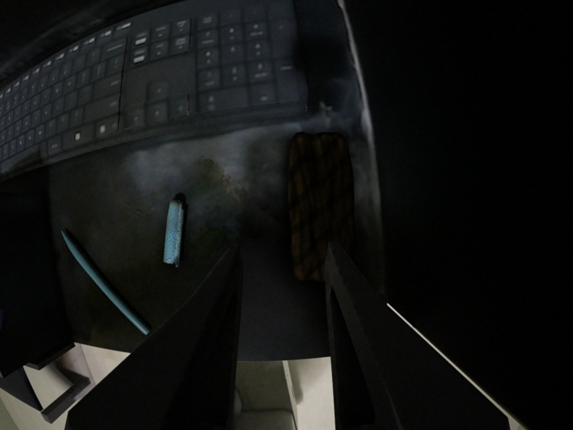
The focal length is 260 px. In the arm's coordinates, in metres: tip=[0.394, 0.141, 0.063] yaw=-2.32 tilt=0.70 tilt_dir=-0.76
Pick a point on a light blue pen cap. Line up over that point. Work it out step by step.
Light blue pen cap: pixel (171, 232)
Going straight down, the gripper lands at: (284, 232)
Gap right in the image ≈ -0.084 m
Gap up in the image ≈ 0.001 m
Image right, in the arm's axes = (cos(yaw), sin(yaw)) = (cos(-2.32), sin(-2.32)) = (-0.681, -0.732)
Image up, in the arm's axes = (-sin(yaw), cos(yaw)) = (0.732, -0.681)
Move = gap right · image right + gap up · image up = -0.084 · (-0.681, -0.732) + 0.001 · (0.732, -0.681) = (0.058, 0.061) m
Goal = tip + move = (0.394, 0.141) + (0.058, 0.061) = (0.452, 0.202) m
Distance to move = √(0.058² + 0.061²) = 0.084 m
Lined up before moving (within 0.02 m)? 0.084 ≥ 0.02, so no
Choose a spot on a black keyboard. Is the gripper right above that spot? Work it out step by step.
Black keyboard: pixel (199, 82)
Going straight down, the gripper lands at: (284, 232)
Gap right in the image ≈ -0.065 m
Gap up in the image ≈ 0.116 m
Image right, in the arm's axes = (cos(yaw), sin(yaw)) = (cos(-2.32), sin(-2.32)) = (-0.681, -0.732)
Image up, in the arm's axes = (-sin(yaw), cos(yaw)) = (0.732, -0.681)
Move = gap right · image right + gap up · image up = -0.065 · (-0.681, -0.732) + 0.116 · (0.732, -0.681) = (0.129, -0.031) m
Goal = tip + move = (0.394, 0.141) + (0.129, -0.031) = (0.523, 0.110) m
Distance to move = √(0.129² + (-0.031)²) = 0.133 m
Lined up (within 0.02 m)? 0.133 ≥ 0.02, so no
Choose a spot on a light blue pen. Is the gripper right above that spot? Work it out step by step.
Light blue pen: pixel (71, 244)
Going straight down, the gripper lands at: (284, 232)
Gap right in the image ≈ -0.199 m
Gap up in the image ≈ -0.014 m
Image right, in the arm's axes = (cos(yaw), sin(yaw)) = (cos(-2.32), sin(-2.32)) = (-0.681, -0.732)
Image up, in the arm's axes = (-sin(yaw), cos(yaw)) = (0.732, -0.681)
Move = gap right · image right + gap up · image up = -0.199 · (-0.681, -0.732) + (-0.014) · (0.732, -0.681) = (0.125, 0.155) m
Goal = tip + move = (0.394, 0.141) + (0.125, 0.155) = (0.519, 0.296) m
Distance to move = √(0.125² + 0.155²) = 0.199 m
Lined up (within 0.02 m)? 0.199 ≥ 0.02, so no
